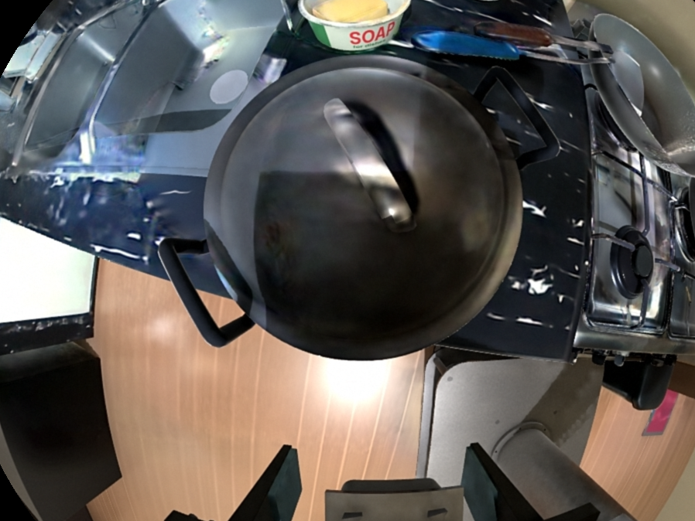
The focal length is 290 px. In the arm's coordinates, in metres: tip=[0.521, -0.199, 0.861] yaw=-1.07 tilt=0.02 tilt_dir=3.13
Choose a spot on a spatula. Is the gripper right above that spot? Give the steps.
Spatula: at (461, 43)
Going straight down, the gripper lands at: (376, 304)
Gap right in the image ≈ 0.097 m
Gap up in the image ≈ 0.360 m
Image right, in the arm's axes = (cos(yaw), sin(yaw)) = (cos(-1.07), sin(-1.07)) = (0.480, -0.877)
Image up, in the arm's axes = (-sin(yaw), cos(yaw)) = (0.877, 0.480)
Move = gap right · image right + gap up · image up = 0.097 · (0.480, -0.877) + 0.360 · (0.877, 0.480) = (0.362, 0.088) m
Goal = tip + move = (0.521, -0.199) + (0.362, 0.088) = (0.883, -0.111) m
Distance to move = √(0.362² + 0.088²) = 0.373 m
Lined up (within 0.02 m)? 0.373 ≥ 0.02, so no
